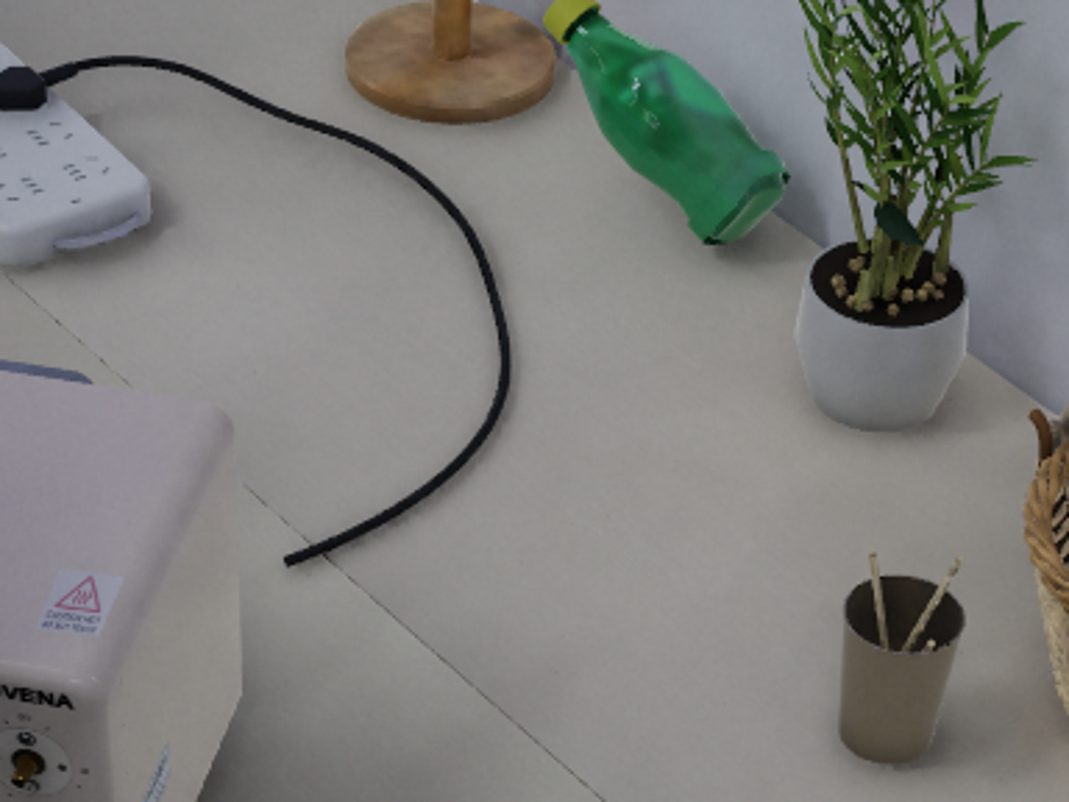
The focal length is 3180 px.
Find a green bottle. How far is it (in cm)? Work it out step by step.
Pixel: (711, 190)
Endpoints: (625, 161), (708, 80)
Size in pixels = √((708 − 625)² + (161 − 80)²) = 116 px
Physical size ≈ 6.2 cm
Distance from the camera = focal length × physical size ÷ size in pixels = 3180 × 6.2 ÷ 116 = 170.0 cm
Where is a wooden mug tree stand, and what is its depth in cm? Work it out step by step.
Pixel: (416, 71)
Endpoints: (345, 62), (556, 62)
Size in pixels = 556 − 345 = 211 px
Physical size ≈ 12.0 cm
Distance from the camera = focal length × physical size ÷ size in pixels = 3180 × 12.0 ÷ 211 = 180.9 cm
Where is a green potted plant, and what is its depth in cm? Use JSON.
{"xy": [867, 335], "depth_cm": 155.4}
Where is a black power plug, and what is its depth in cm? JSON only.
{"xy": [23, 84], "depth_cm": 170.3}
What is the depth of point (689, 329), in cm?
165.3
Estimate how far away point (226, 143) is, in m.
1.75
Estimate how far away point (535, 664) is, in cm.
143.7
